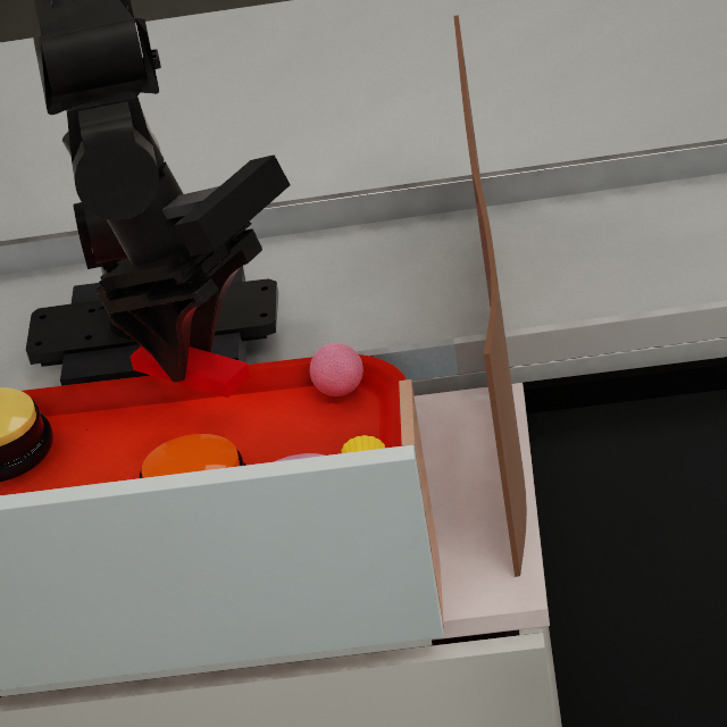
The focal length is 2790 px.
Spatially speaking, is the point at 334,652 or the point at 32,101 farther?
the point at 32,101

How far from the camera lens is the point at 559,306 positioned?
221.5 centimetres

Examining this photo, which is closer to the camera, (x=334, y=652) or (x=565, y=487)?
(x=334, y=652)

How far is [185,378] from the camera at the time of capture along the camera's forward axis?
2053 mm

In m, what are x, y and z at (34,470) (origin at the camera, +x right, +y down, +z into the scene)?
(-0.245, 0.080, 2.081)

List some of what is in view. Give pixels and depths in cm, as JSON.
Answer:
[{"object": "red rectangular block", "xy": [200, 374], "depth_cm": 204.4}, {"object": "pink ball", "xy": [341, 377], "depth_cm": 208.1}]

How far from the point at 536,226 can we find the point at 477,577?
47.1cm

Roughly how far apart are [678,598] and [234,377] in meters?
0.462

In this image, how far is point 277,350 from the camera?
2219 millimetres

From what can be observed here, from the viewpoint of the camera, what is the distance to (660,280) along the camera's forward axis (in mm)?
2226

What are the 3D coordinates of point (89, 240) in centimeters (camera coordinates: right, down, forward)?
(-20.9, -9.4, 213.2)

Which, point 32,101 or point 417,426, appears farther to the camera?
point 32,101

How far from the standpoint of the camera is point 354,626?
73.70 inches

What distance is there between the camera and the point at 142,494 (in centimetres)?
181.1

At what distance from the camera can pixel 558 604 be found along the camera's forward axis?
7.477 ft

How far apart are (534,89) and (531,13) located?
155 millimetres

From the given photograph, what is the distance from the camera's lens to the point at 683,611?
2.285 m

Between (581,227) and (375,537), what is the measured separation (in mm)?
557
